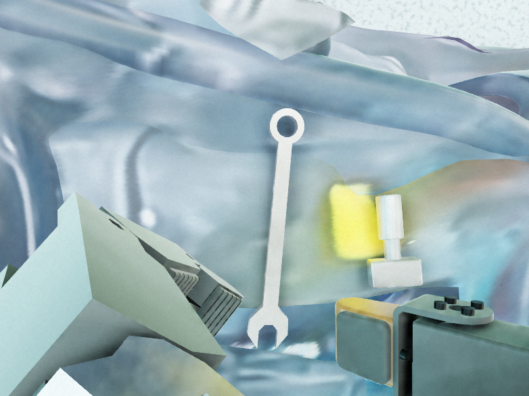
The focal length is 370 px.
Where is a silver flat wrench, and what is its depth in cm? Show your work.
Position in the image: (275, 238)
Edge pixels: (267, 325), (285, 108)
Span in pixels = √((285 - 267)² + (325 - 108)²) = 218 px
Physical span ≈ 9.8 cm
Distance from the camera = focal length · physical span / span in pixels = 370 · 9.8 / 218 = 16.6 cm
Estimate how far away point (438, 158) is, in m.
0.177
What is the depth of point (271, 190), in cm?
17.2
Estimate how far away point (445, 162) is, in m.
0.178
